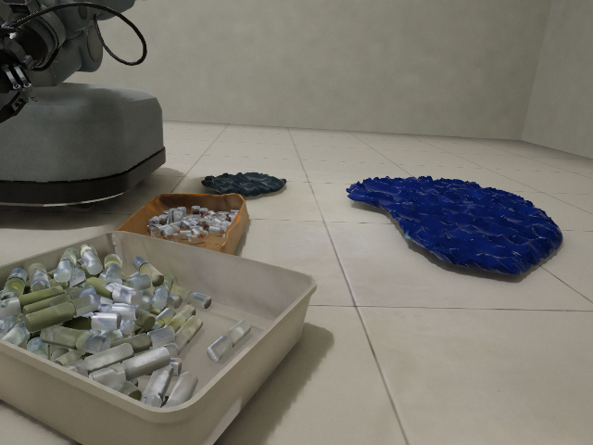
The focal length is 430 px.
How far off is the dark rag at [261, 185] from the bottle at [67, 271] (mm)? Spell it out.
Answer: seven hundred thirty millimetres
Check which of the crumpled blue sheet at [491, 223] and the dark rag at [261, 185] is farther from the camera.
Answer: the dark rag
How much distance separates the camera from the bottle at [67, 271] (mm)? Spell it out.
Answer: five hundred forty-eight millimetres
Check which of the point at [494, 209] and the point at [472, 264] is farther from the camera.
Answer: the point at [494, 209]
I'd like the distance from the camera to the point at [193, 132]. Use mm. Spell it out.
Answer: two thousand four hundred forty-two millimetres
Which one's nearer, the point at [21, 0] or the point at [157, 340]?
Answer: the point at [157, 340]
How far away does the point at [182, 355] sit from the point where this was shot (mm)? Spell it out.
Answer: five hundred twenty millimetres
